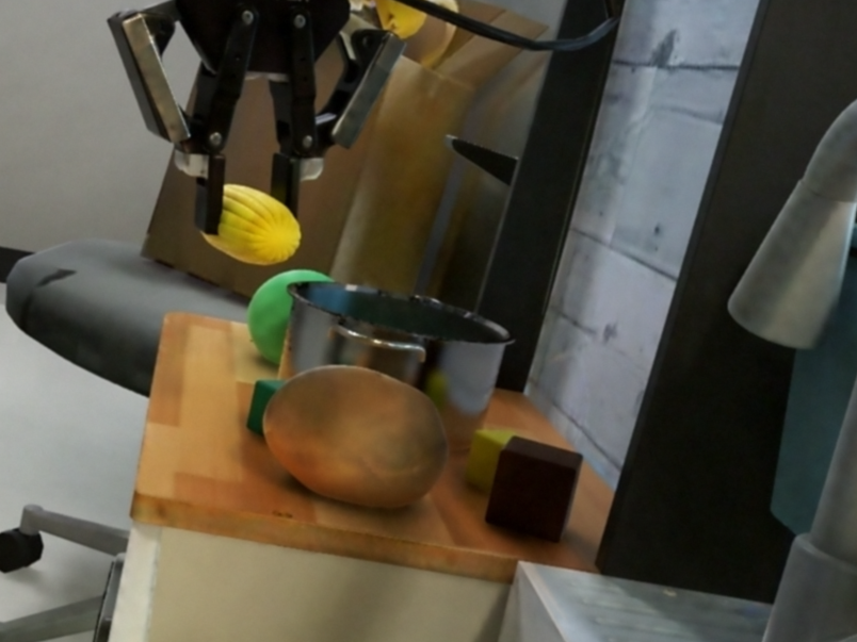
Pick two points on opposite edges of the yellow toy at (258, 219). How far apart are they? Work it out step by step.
Real size: about 3.3 cm
Edge pixels: (238, 259), (270, 197)
Size in pixels = sqrt((270 - 238)^2 + (259 - 197)^2) = 70 px
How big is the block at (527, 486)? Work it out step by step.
Real size: about 3.6 cm
Edge pixels: (494, 478), (573, 499)
Size in pixels = sqrt((573 - 494)^2 + (499 - 478)^2) = 82 px
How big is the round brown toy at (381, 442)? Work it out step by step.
Real size: about 8.3 cm
Edge pixels: (265, 409), (447, 461)
Size in pixels = sqrt((447 - 265)^2 + (461 - 409)^2) = 189 px
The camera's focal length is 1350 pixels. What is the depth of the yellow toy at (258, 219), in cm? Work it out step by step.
Distance = focal length * real size / size in pixels = 1350 * 3.3 / 70 = 63.6 cm
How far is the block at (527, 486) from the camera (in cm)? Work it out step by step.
Distance = focal length * real size / size in pixels = 1350 * 3.6 / 82 = 59.3 cm
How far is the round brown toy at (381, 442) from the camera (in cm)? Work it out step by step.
Distance = focal length * real size / size in pixels = 1350 * 8.3 / 189 = 59.3 cm
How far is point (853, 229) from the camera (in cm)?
49.4
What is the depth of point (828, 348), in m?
0.508
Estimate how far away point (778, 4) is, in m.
0.559
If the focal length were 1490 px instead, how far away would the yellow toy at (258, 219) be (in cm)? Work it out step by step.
Distance = focal length * real size / size in pixels = 1490 * 3.3 / 70 = 70.2 cm
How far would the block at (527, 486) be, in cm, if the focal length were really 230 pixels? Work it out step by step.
Distance = focal length * real size / size in pixels = 230 * 3.6 / 82 = 10.1 cm
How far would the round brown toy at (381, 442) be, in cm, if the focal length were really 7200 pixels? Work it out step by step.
Distance = focal length * real size / size in pixels = 7200 * 8.3 / 189 = 316.2 cm
